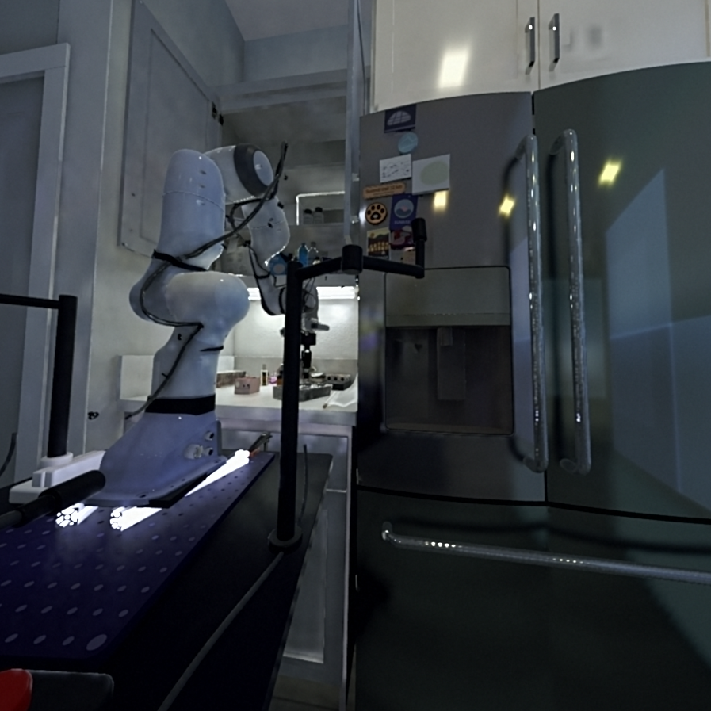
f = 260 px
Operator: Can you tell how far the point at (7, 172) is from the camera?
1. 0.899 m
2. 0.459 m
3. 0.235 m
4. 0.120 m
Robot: 1. 0.899 m
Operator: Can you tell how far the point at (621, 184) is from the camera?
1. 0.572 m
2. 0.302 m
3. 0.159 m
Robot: 1. 0.572 m
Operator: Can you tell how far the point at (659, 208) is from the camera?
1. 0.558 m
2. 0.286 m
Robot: 1. 0.558 m
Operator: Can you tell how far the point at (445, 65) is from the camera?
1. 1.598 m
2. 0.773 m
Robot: 2. 0.773 m
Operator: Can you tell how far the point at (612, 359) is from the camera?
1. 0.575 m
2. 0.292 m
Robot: 1. 0.575 m
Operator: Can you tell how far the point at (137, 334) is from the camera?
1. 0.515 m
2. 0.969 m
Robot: 2. 0.969 m
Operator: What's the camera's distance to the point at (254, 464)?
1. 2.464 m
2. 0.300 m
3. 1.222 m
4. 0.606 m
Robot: 4. 0.606 m
